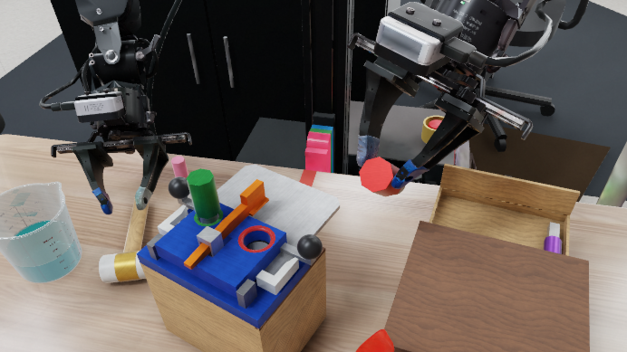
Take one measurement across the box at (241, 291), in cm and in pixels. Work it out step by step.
True span ≈ 19.7 cm
Endpoints: (144, 247), (318, 326)
Span in pixels = √((318 − 144)² + (326 − 247)²) = 191 px
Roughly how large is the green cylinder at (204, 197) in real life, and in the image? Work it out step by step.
True span ≈ 5.3 cm
Endpoints: (197, 169), (212, 223)
Span in pixels = √((212 − 197)² + (223 − 169)²) = 56 px
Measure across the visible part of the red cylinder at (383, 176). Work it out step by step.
True span ≈ 2.7 cm
Endpoints: (374, 192), (391, 163)
Span in pixels = √((391 − 374)² + (192 − 163)²) = 34 px
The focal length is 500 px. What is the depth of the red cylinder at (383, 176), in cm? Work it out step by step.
Depth = focal length × true span / span in pixels = 500 × 2.7 / 34 = 39.7 cm
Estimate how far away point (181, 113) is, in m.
1.505
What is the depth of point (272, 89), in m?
1.375
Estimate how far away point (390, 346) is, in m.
0.337
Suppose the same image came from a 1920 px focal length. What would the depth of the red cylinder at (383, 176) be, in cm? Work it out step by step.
Depth = focal length × true span / span in pixels = 1920 × 2.7 / 34 = 152.5 cm
